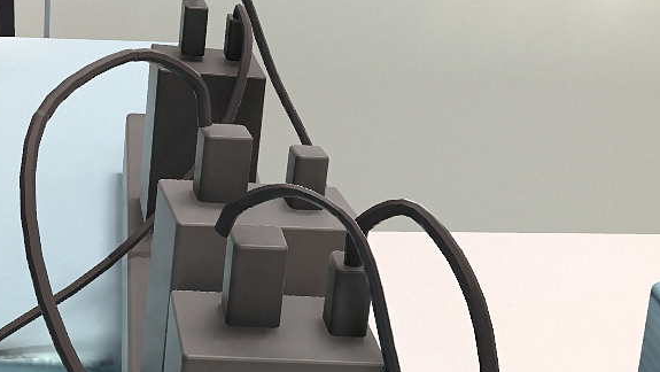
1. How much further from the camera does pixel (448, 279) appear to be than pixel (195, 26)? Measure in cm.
80.0 cm
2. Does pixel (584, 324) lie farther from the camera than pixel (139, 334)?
yes
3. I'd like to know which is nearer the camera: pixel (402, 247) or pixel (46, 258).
pixel (46, 258)
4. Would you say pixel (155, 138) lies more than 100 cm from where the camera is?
no
